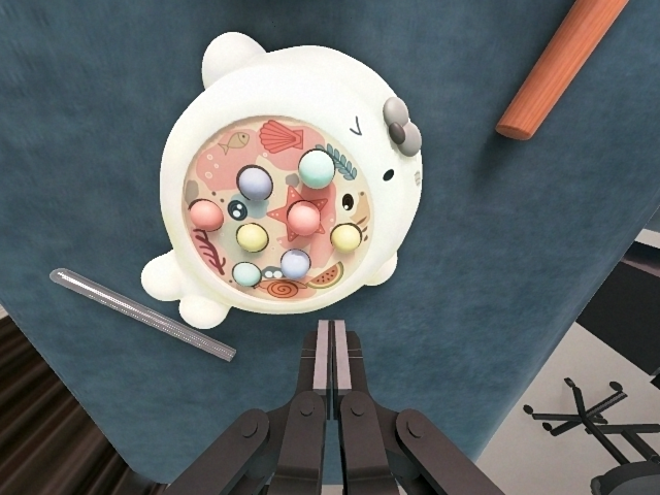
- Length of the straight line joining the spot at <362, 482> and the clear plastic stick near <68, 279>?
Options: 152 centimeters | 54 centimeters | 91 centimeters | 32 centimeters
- 32 centimeters
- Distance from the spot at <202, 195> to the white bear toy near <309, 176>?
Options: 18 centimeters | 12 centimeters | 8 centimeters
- 8 centimeters
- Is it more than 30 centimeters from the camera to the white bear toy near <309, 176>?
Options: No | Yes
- No
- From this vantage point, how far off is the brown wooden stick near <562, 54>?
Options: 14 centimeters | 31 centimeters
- 14 centimeters
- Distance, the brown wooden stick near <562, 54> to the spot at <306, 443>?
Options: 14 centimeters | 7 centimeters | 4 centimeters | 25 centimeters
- 25 centimeters
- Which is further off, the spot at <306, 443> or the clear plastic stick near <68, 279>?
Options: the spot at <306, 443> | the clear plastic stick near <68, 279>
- the clear plastic stick near <68, 279>
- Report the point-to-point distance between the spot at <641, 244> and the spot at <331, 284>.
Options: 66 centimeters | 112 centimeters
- 66 centimeters
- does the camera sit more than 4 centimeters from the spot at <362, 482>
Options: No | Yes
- Yes
